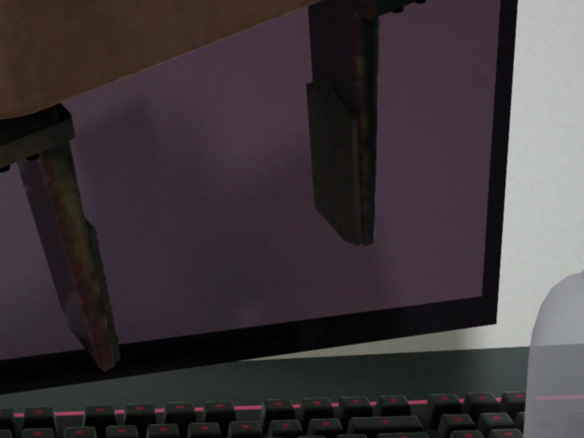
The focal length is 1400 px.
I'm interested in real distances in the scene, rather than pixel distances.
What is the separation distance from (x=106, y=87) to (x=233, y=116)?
48mm

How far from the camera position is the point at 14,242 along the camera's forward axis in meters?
0.46

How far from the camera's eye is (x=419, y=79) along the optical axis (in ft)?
1.69

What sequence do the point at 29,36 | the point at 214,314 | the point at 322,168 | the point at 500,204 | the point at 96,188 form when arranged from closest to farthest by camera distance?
1. the point at 29,36
2. the point at 322,168
3. the point at 96,188
4. the point at 214,314
5. the point at 500,204

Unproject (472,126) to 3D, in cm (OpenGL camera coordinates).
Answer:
(6.8, 3.5, -52.9)

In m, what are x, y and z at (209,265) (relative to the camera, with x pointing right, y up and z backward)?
(-0.029, -0.017, -0.496)

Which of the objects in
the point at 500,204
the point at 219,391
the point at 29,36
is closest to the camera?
the point at 29,36

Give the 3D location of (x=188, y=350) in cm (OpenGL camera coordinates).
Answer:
(-3.7, -4.7, -50.1)

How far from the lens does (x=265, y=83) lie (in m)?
0.49

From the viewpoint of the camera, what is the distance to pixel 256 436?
0.63 m

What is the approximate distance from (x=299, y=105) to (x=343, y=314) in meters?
0.08

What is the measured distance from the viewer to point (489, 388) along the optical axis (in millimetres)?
756

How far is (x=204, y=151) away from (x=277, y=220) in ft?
0.13

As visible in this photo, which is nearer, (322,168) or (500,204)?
(322,168)

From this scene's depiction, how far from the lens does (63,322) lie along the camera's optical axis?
477mm

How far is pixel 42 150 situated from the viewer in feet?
1.13

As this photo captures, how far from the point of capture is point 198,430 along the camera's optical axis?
24.77 inches

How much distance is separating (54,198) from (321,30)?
9.7 cm

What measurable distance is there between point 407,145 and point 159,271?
0.343 ft

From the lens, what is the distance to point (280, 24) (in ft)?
1.59

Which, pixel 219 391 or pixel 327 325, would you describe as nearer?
pixel 327 325

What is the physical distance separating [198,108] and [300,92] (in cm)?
3.9
